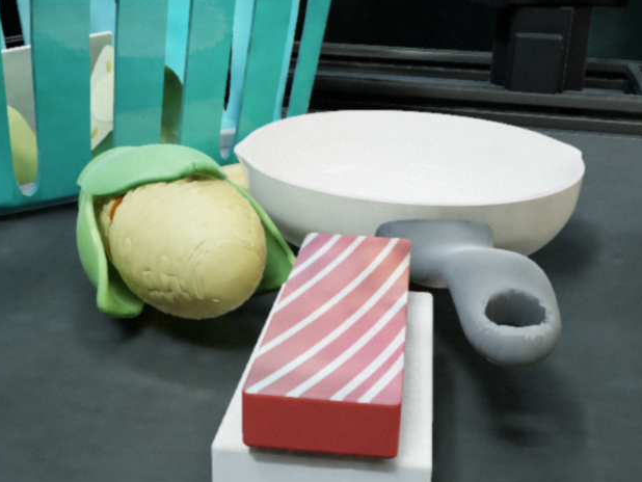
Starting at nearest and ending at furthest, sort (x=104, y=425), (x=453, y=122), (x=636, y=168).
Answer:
(x=104, y=425), (x=453, y=122), (x=636, y=168)

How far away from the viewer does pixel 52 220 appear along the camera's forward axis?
312mm

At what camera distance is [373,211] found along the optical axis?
0.798ft

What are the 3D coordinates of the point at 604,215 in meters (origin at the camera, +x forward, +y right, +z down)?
(0.337, 0.113, -0.010)

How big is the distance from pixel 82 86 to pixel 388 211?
132 mm

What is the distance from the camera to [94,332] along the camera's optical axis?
0.737 feet

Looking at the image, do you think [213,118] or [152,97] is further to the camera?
[213,118]

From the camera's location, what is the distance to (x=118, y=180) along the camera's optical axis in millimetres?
225

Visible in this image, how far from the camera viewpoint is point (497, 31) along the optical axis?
1.700 ft

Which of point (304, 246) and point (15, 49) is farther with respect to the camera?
point (15, 49)

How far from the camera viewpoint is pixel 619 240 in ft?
1.011

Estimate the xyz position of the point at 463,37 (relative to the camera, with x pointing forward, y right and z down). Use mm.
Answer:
(746, 125, -177)

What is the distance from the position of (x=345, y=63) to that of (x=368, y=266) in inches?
20.89

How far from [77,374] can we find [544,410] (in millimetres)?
111

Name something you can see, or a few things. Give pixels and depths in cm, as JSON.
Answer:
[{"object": "toy pan", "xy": [399, 166], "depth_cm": 34.8}, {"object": "red striped block", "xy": [304, 397], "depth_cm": 12.9}]

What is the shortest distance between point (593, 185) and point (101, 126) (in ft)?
0.707

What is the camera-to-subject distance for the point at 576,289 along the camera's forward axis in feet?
0.861

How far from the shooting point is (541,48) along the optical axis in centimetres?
48.9
